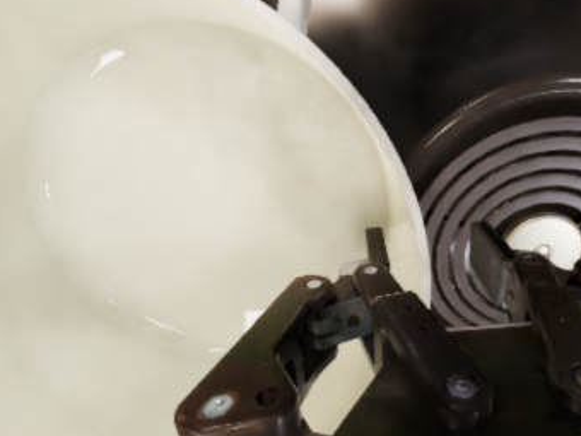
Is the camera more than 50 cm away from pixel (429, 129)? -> no
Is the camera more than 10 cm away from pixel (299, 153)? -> yes
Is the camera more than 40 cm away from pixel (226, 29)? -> no
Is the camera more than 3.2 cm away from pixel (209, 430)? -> yes
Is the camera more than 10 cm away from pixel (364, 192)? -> yes
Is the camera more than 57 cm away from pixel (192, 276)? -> no
